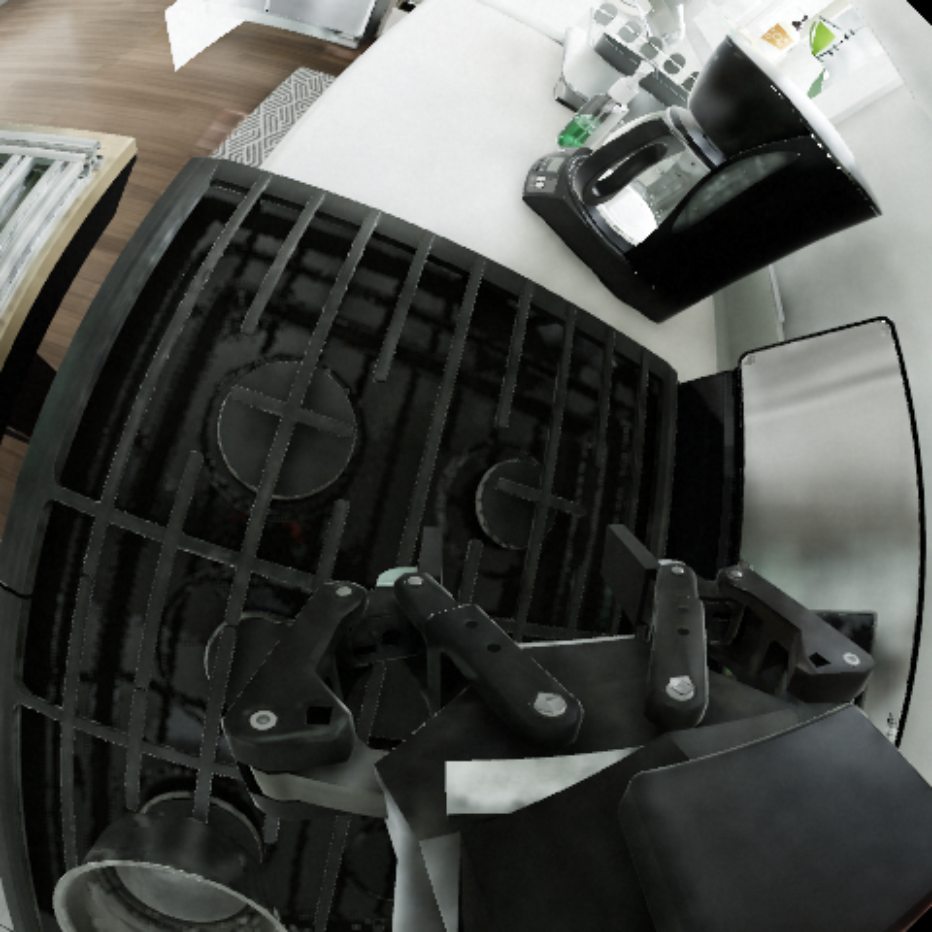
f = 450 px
Input: up/down in my cam frame to face the spot at (x=193, y=587)
Tell me briefly.
Output: In the picture, down.
Input: does the gripper need to shift right to line up with the black coffee maker at pixel (x=740, y=233)
Output: Yes.
Input: To have my jaws aim straight at the spot at (x=303, y=200), which way in my camera view: up or down? Answer in a sentence.
Output: Go up to aim at the spot at (x=303, y=200).
